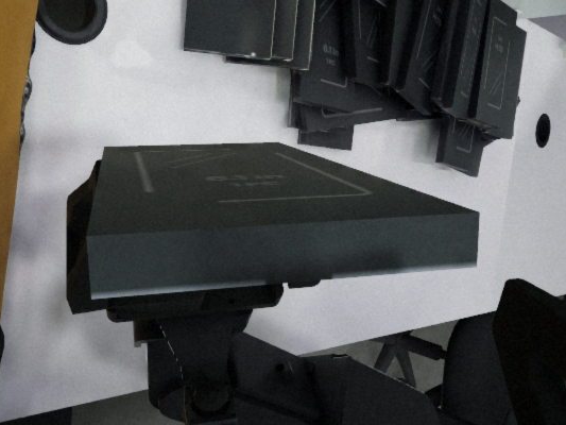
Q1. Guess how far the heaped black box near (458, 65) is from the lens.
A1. 0.768 metres

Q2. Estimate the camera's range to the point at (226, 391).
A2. 0.296 metres

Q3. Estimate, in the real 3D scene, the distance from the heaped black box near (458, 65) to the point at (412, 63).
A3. 0.079 metres

